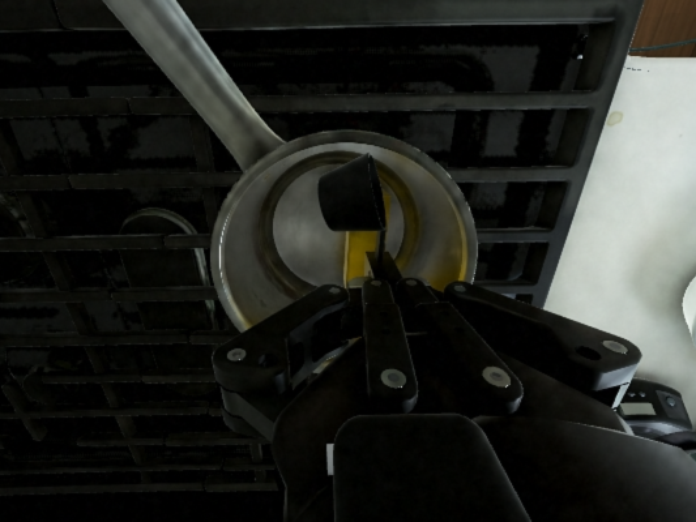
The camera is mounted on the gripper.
<question>Need the farther of the spot at pixel (180, 192) and the black coffee scoop seen at (361, 195) from the camera. Reply in plain English.</question>
<answer>The spot at pixel (180, 192), it's more distant.</answer>
<question>Find the distance between the spot at pixel (664, 166) and the camera. Reply in plain English.</question>
<answer>It's roughly 28.7 centimeters from the lens.</answer>
<question>Tell me how far into the scene the spot at pixel (566, 193) sits, measured from the camera. Reply in plain English.</question>
<answer>It's roughly 25.1 centimeters from the lens.</answer>
<question>The spot at pixel (538, 386) and the spot at pixel (664, 166): distance? Reply in plain English.</question>
<answer>Around 32.6 centimeters, point to point.</answer>
